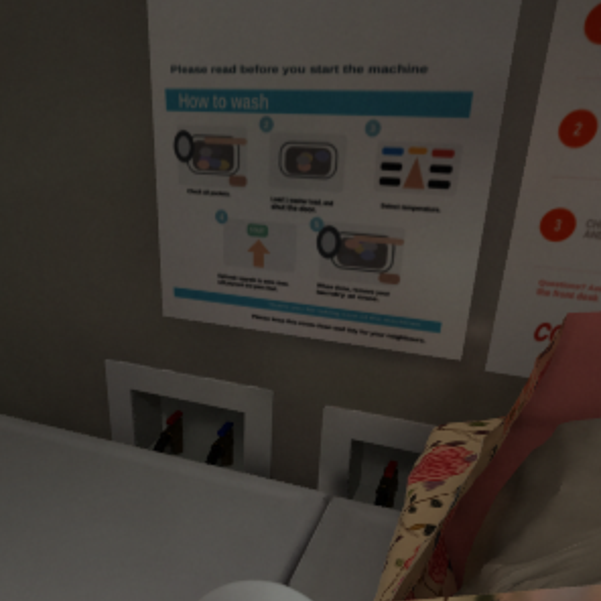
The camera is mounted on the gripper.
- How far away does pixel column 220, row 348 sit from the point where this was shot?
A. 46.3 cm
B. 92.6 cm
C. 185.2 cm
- B.
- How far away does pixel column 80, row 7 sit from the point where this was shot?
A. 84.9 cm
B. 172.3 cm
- A.
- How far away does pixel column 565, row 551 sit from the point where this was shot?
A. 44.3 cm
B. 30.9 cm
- B.
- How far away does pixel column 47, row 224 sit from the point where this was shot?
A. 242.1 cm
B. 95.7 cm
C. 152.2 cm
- B.
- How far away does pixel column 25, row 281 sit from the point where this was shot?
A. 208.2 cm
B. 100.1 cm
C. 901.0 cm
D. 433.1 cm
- B.
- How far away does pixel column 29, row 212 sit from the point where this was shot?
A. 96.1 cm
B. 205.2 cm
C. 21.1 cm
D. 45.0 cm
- A.
